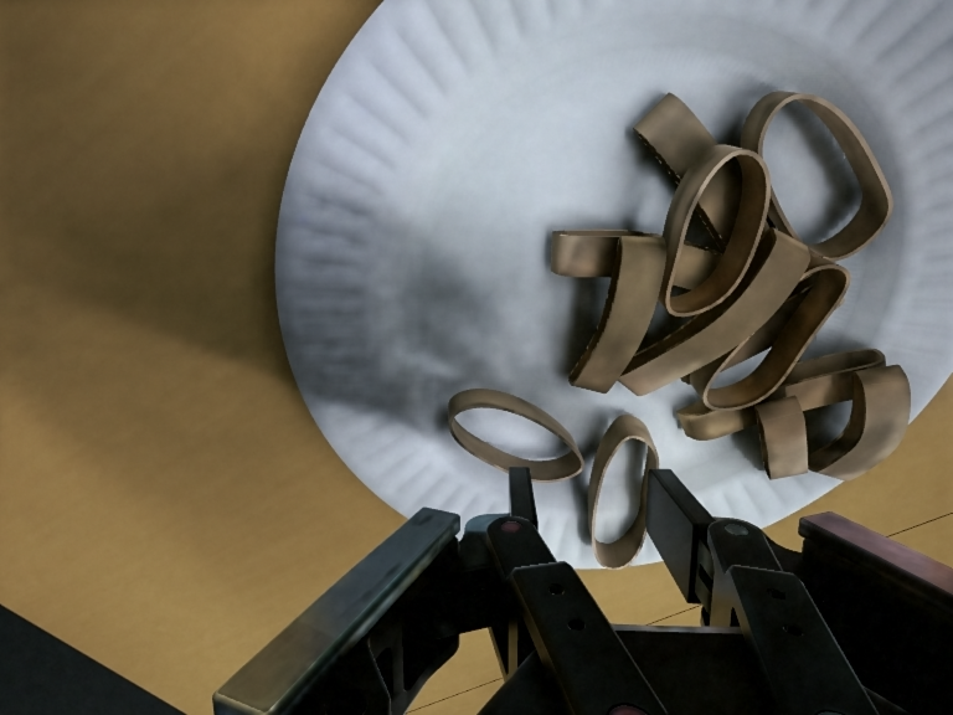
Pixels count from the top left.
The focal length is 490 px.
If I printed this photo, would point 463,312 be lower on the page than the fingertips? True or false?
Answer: False.
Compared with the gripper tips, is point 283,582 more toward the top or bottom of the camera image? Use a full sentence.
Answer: Point 283,582 is closer to the bottom edge than the gripper tips.
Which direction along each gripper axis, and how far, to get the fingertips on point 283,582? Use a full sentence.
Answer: The fingertips will meet point 283,582 after a gripper-frame move of 13.3 cm to the left, 7.6 cm down and 5.9 cm forward.
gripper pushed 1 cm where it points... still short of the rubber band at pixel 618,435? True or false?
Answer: True
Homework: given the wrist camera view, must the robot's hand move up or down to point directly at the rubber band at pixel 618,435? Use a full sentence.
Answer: In image space, the end effector points at the rubber band at pixel 618,435 after moving up.
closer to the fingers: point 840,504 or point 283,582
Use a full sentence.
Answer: In the comparison of point 840,504 and point 283,582, the gripper's nearest is point 840,504.
